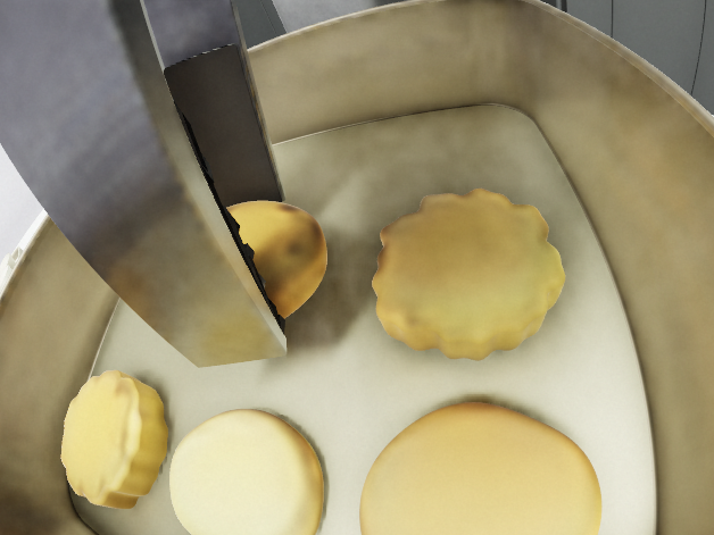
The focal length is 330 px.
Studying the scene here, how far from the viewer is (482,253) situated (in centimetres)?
6.6

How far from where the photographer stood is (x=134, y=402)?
0.07 metres

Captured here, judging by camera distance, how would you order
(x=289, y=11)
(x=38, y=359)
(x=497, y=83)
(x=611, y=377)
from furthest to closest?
(x=289, y=11) → (x=497, y=83) → (x=38, y=359) → (x=611, y=377)

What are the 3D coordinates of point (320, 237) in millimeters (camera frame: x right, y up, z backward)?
(-9, 7, -75)

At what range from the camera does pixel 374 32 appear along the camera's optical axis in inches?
4.16

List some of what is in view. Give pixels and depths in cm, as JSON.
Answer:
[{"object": "pale yellow oval cookie", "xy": [264, 492], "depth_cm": 5.5}, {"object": "scalloped round cookie", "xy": [102, 440], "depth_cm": 6.5}, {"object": "yellow scalloped cookie", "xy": [508, 276], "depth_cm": 6.1}]

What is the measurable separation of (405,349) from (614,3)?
1.65 m

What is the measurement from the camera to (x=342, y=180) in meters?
0.12

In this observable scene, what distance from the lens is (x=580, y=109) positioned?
0.07 m

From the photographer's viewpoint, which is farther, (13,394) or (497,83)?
(497,83)

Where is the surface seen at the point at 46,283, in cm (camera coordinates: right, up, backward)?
(-12.0, -0.6, -8.7)

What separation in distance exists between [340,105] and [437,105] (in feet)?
0.14

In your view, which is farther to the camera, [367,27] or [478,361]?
[367,27]

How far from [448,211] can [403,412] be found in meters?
0.05

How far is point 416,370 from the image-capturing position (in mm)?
70

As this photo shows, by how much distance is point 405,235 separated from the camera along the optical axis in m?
0.08

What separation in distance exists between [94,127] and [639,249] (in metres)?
0.09

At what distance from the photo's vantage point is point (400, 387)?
0.225ft
